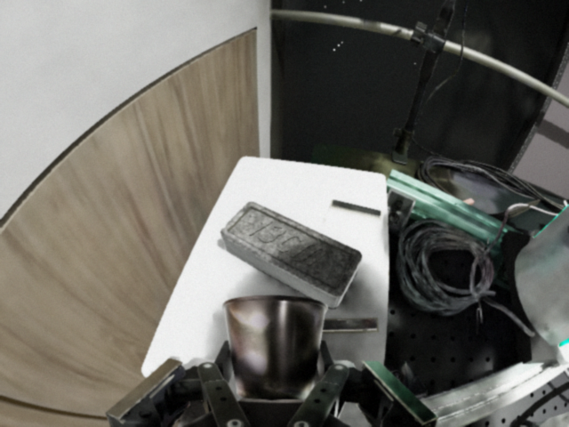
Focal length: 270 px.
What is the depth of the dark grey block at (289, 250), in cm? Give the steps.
True size: about 5.6 cm
Endpoints: (274, 279), (303, 225)
Apparent size = sqrt((303 - 274)^2 + (279 - 225)^2) = 61 px
Distance from the camera = focal length * true size / apparent size = 270 * 5.6 / 61 = 24.8 cm
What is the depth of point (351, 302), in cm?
23.0
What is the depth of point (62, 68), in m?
0.197
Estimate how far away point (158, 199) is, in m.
0.459
